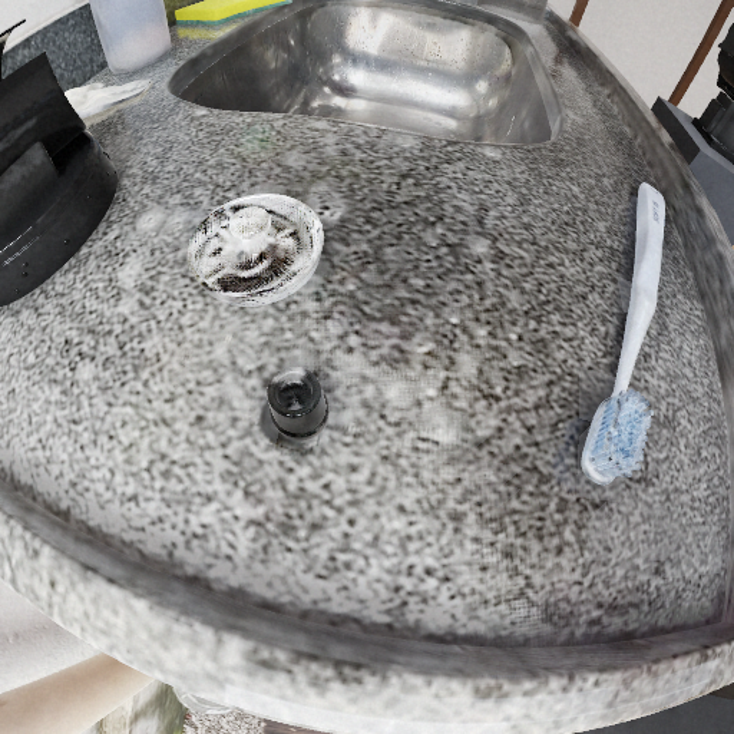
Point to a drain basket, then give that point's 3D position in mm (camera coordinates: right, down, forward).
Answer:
(264,228), at (-30, -40, 103)

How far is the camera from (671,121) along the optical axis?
0.28 metres

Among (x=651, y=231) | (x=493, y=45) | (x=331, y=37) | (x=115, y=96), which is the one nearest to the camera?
(x=651, y=231)

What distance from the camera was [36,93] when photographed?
0.231ft

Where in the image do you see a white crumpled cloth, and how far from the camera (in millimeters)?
(96, 96), 160 millimeters

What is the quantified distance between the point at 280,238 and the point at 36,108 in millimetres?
109

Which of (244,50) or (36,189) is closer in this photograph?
(36,189)

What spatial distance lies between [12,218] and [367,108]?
1.655ft

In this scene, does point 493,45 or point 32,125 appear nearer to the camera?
point 32,125

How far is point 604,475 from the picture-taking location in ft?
0.30

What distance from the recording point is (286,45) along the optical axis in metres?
0.35

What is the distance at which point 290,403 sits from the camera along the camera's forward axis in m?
0.09

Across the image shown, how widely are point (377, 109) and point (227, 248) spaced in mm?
481

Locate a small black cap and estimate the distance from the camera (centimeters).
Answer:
(307,407), 8.1 centimeters

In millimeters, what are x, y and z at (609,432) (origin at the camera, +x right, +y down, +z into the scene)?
(65, 18, 87)

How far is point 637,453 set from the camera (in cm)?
8.5

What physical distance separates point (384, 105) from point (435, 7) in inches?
6.79

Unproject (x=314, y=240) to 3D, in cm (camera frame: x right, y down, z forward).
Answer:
(-1.7, -4.1, 11.8)

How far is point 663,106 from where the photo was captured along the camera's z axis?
287 mm

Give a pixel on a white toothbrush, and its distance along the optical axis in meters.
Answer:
(604, 462), 0.086 meters

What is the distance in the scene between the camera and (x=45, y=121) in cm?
8.1
